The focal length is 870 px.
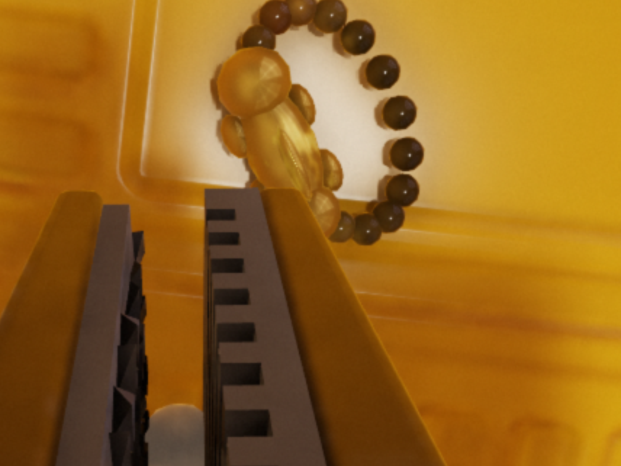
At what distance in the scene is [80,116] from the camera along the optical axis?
13.0 centimetres

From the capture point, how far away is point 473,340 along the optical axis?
14.2 centimetres

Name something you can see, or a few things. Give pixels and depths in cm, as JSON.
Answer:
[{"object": "bead bracelet", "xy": [267, 122], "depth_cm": 12.5}]

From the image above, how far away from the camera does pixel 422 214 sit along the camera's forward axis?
140mm

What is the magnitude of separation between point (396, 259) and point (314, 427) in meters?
0.10

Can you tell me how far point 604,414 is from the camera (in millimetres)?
146

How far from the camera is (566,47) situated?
0.14 metres

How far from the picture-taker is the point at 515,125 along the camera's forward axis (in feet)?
0.46

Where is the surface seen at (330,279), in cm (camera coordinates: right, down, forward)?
(0.1, 0.3, 5.2)

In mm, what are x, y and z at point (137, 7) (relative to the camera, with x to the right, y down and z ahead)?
(-26, -33, 130)

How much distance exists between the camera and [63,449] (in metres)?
0.04

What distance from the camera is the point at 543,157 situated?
14.2 centimetres
